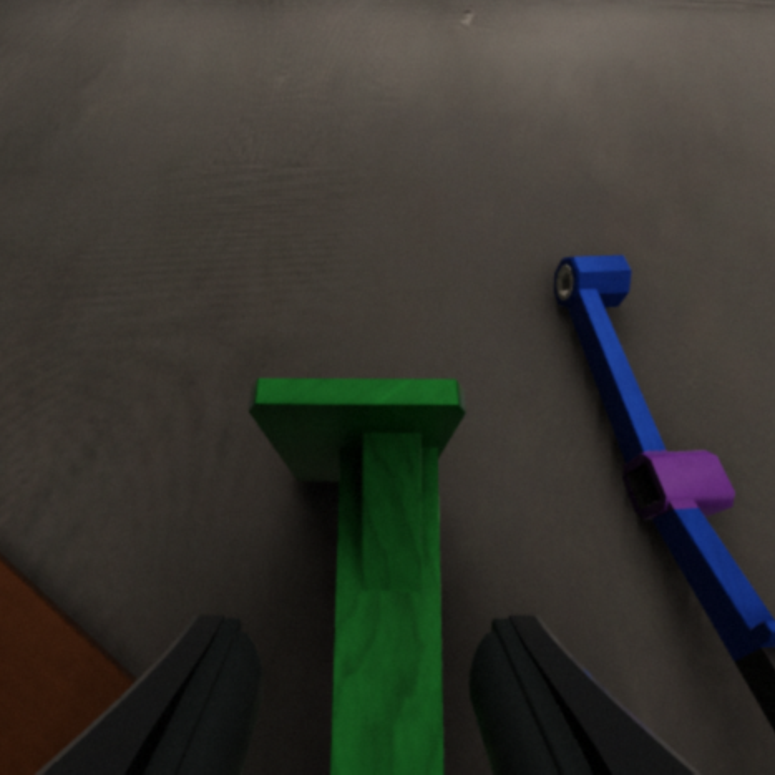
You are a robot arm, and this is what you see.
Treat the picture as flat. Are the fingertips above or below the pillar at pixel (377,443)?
below

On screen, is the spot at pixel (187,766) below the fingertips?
yes

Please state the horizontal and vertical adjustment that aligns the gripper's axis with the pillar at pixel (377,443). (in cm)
right by 0.3; up by 5.0

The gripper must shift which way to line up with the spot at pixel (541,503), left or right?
right

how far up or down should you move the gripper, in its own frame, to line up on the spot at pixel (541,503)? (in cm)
up by 1.7

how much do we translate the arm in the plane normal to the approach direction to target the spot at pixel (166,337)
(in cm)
left by 8.7; up by 7.5

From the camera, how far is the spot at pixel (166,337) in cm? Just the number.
19.4

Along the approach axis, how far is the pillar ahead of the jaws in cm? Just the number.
0.6

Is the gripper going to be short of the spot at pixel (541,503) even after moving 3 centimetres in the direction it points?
yes

